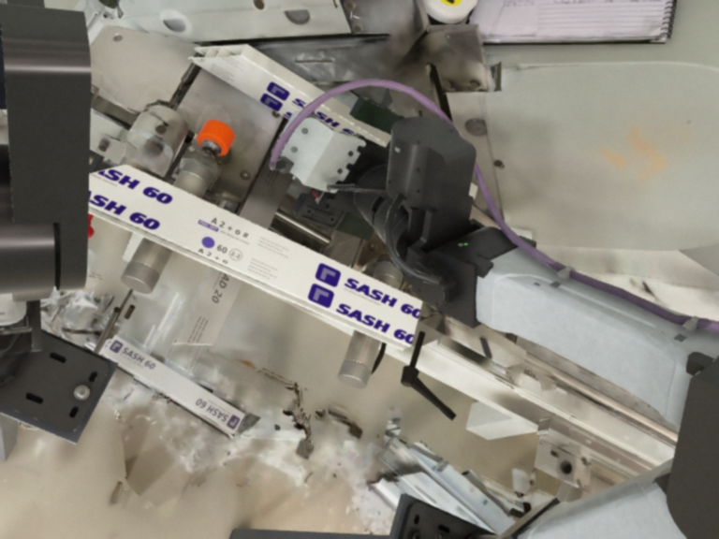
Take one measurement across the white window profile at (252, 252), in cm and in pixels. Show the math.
Physical span ≈ 5.9 cm
Edge pixels: (241, 279), (264, 227)
Span in pixels = √((264 − 241)² + (279 − 227)²) = 57 px
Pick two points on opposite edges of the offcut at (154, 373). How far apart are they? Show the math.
Physical span ≈ 35.2 cm
Edge pixels: (107, 344), (239, 425)
Span in pixels = √((239 − 107)² + (425 − 344)²) = 155 px
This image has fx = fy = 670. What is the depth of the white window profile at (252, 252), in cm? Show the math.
Depth = focal length × physical span / span in pixels = 670 × 5.9 / 57 = 69.4 cm
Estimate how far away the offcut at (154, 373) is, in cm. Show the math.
Depth = focal length × physical span / span in pixels = 670 × 35.2 / 155 = 152.2 cm
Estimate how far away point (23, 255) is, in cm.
26.0
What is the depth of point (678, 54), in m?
0.651
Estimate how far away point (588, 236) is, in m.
0.901
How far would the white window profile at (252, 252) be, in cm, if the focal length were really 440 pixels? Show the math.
Depth = focal length × physical span / span in pixels = 440 × 5.9 / 57 = 45.5 cm
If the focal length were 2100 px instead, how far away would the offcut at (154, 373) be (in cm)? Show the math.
Depth = focal length × physical span / span in pixels = 2100 × 35.2 / 155 = 476.9 cm
